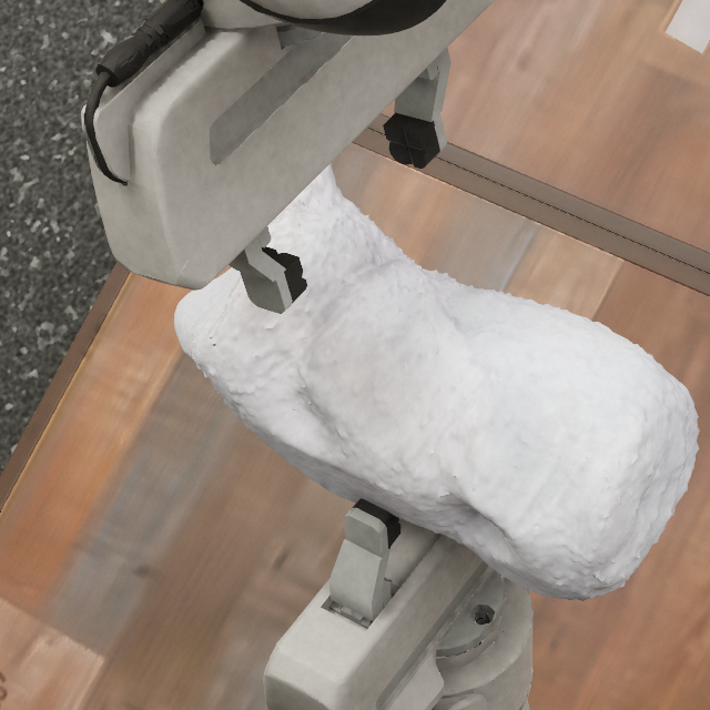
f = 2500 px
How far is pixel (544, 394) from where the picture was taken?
36.6 in.
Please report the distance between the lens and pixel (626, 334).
54.3 in.
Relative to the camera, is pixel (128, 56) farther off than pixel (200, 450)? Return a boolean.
False
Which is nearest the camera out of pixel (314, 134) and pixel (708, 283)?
Pixel (314, 134).
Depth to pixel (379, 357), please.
37.1 in.
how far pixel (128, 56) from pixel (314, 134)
3.7 in.
